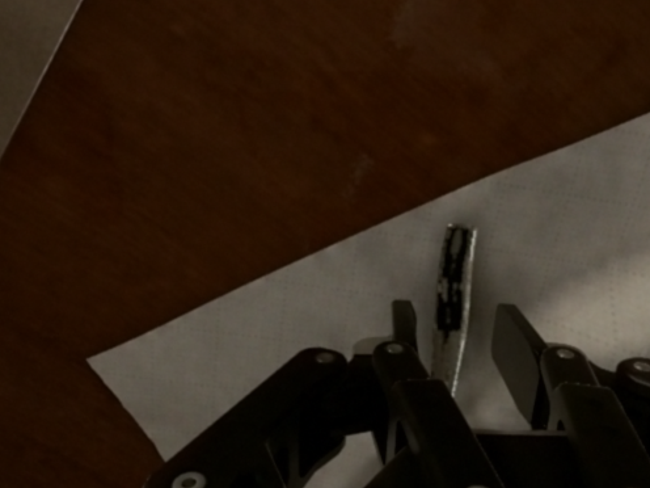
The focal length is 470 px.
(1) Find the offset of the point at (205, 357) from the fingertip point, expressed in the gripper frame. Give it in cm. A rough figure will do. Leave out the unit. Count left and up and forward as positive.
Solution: +10, -2, +2
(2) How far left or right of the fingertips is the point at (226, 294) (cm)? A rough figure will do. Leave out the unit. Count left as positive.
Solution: +9
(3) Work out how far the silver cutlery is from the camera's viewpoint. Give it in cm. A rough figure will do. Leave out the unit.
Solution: 19
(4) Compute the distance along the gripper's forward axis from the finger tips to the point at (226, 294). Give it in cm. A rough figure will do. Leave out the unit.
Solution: 2
